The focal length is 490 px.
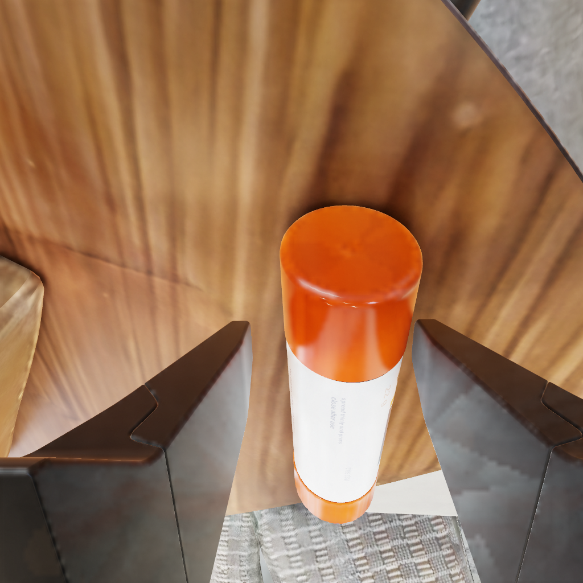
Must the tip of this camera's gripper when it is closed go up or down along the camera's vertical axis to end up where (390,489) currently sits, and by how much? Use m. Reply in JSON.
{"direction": "down", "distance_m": 0.271}

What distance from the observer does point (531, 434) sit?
61 millimetres

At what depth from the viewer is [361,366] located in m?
0.091

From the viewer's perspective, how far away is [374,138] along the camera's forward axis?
0.287ft

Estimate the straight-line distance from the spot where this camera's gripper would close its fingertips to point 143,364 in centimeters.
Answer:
7.8

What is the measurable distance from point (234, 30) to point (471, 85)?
0.039 meters

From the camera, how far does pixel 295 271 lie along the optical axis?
0.084m

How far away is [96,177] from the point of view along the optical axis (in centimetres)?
10.7

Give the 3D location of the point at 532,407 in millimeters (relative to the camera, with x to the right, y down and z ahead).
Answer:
(32, 16, 66)

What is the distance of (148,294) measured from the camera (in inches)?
5.24

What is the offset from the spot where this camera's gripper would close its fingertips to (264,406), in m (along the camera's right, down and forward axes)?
(-0.018, 0.027, 0.054)

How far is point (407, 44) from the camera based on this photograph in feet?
0.247

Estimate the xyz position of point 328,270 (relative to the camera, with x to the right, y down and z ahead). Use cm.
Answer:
(0.6, -0.4, 8.4)

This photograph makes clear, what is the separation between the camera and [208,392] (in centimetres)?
7.4

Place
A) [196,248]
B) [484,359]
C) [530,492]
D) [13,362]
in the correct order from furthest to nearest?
[13,362] → [196,248] → [484,359] → [530,492]

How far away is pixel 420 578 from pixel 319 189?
46.90 inches

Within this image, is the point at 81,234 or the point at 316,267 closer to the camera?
the point at 316,267

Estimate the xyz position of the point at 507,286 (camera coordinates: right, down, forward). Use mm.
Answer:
(47, -1, 106)

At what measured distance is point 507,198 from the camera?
91 mm

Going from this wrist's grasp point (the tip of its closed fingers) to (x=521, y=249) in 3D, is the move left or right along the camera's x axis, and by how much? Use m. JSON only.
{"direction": "right", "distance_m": 0.037}

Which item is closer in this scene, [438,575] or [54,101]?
[54,101]

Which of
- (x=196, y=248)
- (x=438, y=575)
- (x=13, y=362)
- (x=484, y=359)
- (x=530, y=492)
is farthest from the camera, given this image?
(x=438, y=575)

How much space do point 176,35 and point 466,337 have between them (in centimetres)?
7.4

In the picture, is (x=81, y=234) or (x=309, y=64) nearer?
(x=309, y=64)

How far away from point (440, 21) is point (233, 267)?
0.068 meters

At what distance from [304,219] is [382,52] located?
31mm

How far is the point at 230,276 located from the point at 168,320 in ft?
0.098
